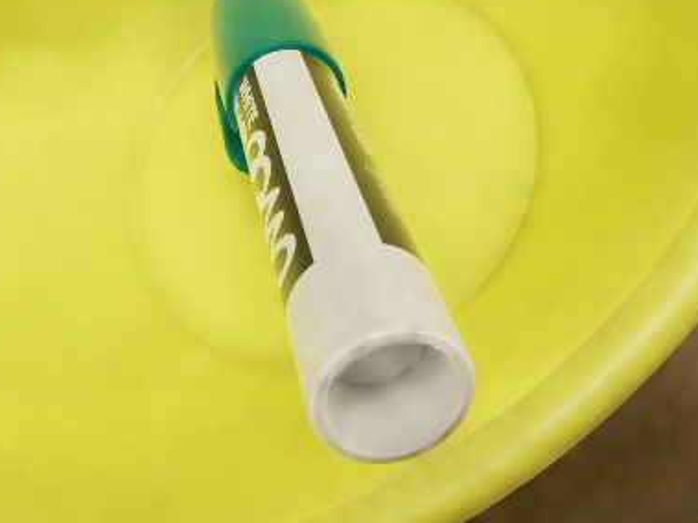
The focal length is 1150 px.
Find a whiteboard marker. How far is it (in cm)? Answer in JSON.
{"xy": [369, 315], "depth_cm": 11.8}
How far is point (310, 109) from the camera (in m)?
0.162
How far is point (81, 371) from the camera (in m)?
0.187
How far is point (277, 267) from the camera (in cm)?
13.9
